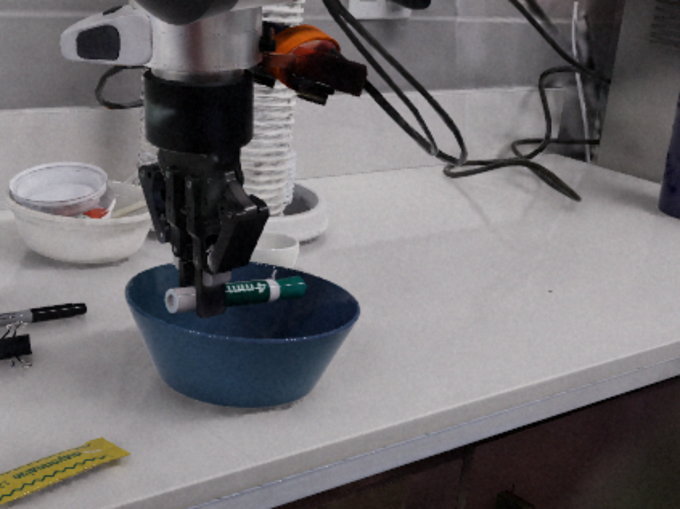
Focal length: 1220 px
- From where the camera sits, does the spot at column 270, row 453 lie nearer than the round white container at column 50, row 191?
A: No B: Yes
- B
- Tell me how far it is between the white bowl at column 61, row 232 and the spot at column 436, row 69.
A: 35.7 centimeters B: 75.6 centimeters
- B
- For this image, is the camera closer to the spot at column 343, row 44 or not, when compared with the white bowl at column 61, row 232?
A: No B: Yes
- A
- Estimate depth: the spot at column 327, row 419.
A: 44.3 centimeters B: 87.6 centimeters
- B
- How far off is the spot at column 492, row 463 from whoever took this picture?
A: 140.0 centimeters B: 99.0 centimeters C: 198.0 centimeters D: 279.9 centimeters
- B
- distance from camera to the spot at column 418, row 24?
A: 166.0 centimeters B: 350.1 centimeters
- A
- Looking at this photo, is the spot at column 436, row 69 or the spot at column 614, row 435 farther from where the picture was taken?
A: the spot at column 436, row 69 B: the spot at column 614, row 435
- A
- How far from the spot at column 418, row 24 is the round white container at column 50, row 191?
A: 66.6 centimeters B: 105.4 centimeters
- A
